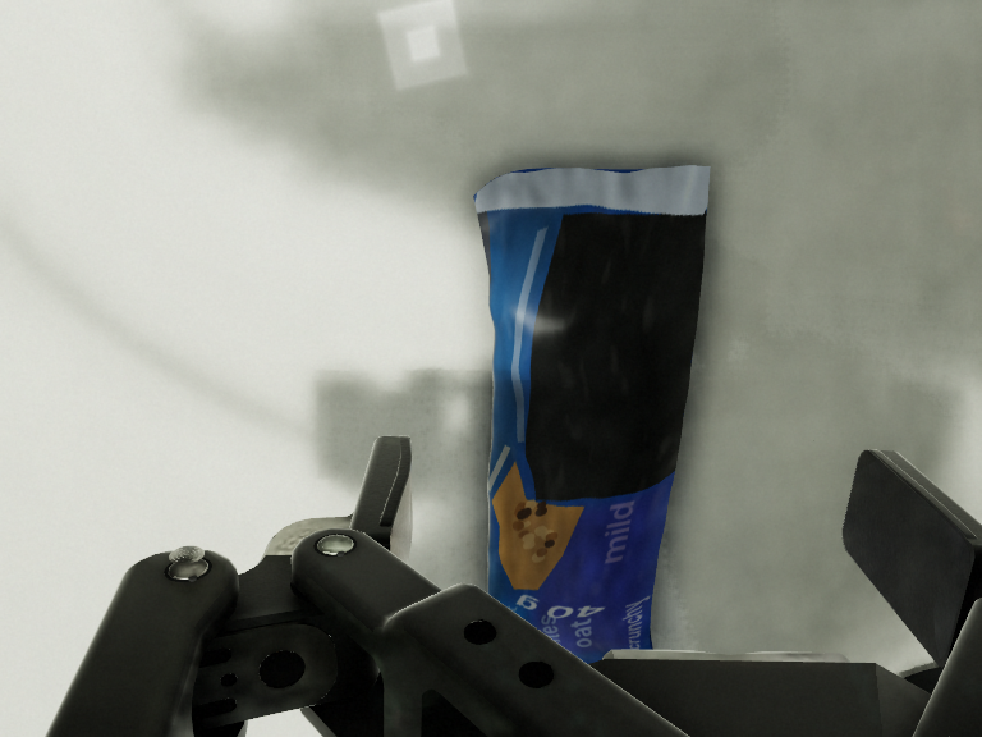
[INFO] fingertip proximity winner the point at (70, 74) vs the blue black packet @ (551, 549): The blue black packet @ (551, 549).
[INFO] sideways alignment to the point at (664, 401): Right 15 mm.
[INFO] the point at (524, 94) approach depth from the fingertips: 37 mm.
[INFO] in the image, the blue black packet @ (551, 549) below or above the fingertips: Below.
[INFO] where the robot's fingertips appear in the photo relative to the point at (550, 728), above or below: Above.
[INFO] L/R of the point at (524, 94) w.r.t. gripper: Left.
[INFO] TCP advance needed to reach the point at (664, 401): 27 mm.
